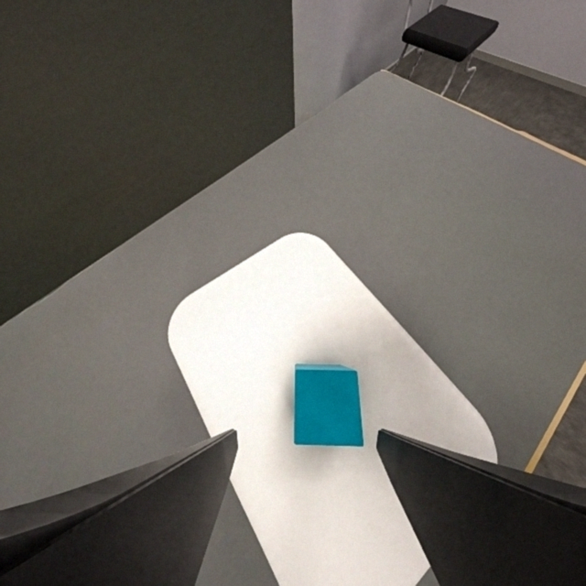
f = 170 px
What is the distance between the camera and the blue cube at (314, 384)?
10.7 cm
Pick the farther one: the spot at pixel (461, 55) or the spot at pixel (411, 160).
the spot at pixel (461, 55)
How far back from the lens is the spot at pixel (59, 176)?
59.2 cm
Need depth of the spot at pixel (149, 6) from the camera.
51.3 cm
